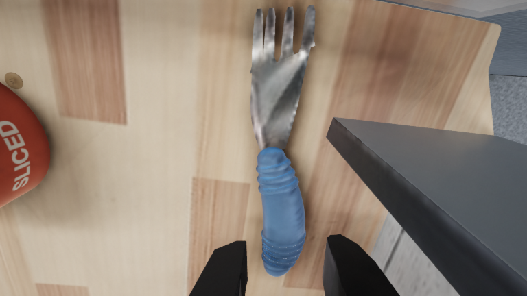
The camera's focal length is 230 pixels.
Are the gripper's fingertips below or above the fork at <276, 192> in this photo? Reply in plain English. In the photo, the gripper's fingertips are below the fork at <276, 192>.
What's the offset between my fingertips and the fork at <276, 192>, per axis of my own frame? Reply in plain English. It's 0 inches left, 1 inch up and 0 inches forward.
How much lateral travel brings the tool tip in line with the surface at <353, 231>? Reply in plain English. 2 inches right.
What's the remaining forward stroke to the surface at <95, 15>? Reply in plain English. Estimated 1 inch.
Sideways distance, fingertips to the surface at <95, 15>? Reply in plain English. About 3 inches left.
